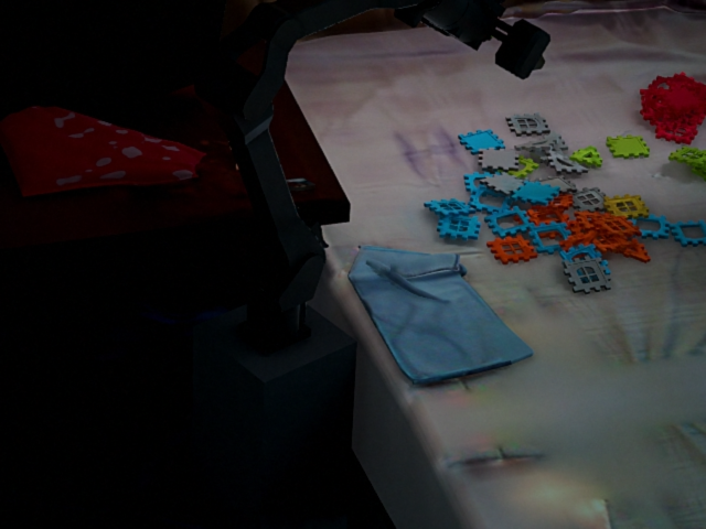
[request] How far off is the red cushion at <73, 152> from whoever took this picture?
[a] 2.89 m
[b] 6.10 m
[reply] [a]
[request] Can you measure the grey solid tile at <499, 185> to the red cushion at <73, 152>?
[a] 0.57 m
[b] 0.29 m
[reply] [a]
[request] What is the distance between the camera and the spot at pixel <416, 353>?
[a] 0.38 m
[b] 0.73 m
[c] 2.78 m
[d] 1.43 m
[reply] [c]
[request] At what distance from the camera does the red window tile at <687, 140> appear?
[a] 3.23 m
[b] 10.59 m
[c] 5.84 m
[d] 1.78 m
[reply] [a]
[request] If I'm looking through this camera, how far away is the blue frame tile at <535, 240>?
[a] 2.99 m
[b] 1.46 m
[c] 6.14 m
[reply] [a]
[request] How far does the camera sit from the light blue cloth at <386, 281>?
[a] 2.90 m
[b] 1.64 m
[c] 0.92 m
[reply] [a]
